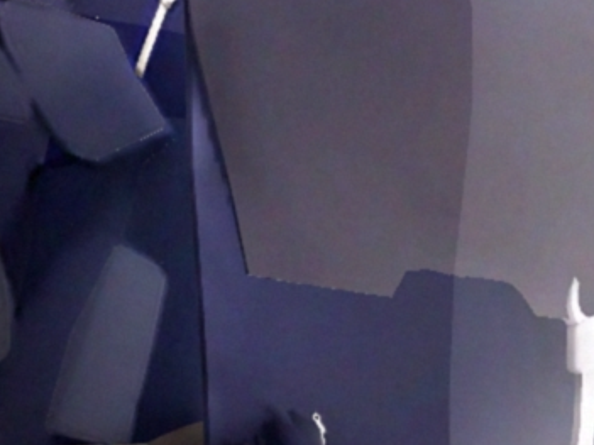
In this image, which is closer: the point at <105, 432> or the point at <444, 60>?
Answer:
the point at <444, 60>
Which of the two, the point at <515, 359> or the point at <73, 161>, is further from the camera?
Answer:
the point at <73, 161>
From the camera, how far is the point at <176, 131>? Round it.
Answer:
49 centimetres
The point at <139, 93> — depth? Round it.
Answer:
48 centimetres
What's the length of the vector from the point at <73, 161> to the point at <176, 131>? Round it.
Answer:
8 centimetres
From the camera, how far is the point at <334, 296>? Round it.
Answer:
11 centimetres
